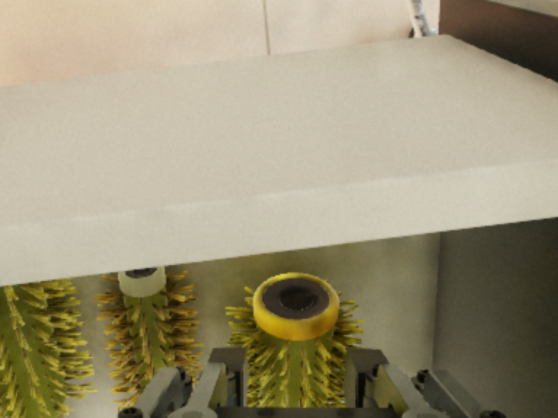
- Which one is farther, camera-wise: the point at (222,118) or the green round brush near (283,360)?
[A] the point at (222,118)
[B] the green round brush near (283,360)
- [B] the green round brush near (283,360)
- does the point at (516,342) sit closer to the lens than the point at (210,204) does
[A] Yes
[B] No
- [B] No
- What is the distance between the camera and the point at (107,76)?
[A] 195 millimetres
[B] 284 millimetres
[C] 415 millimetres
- [A] 195 millimetres
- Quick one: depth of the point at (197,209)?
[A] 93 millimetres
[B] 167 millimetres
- [A] 93 millimetres
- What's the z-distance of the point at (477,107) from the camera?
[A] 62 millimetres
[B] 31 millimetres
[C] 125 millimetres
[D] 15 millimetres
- [C] 125 millimetres
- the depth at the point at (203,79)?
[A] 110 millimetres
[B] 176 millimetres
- [B] 176 millimetres
